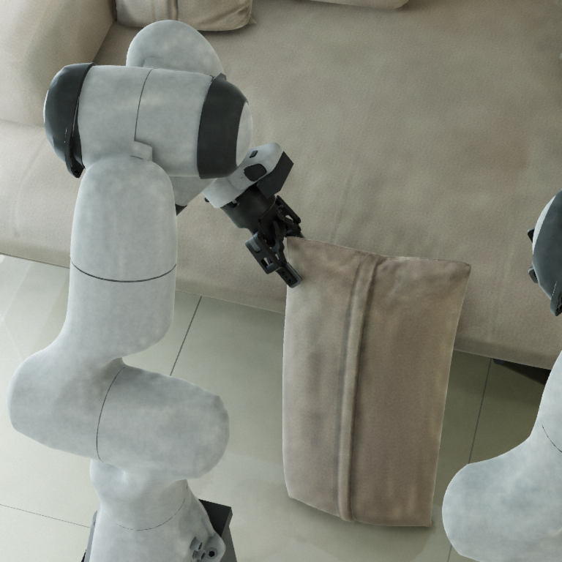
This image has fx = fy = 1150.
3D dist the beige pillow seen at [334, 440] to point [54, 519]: 0.55 meters
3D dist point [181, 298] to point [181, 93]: 1.15 meters
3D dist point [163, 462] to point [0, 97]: 0.98 meters
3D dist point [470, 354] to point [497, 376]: 0.07 meters
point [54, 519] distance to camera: 2.03 meters
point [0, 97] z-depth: 1.98 meters
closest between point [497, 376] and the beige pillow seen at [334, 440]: the beige pillow seen at [334, 440]
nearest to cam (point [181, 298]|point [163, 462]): point [163, 462]
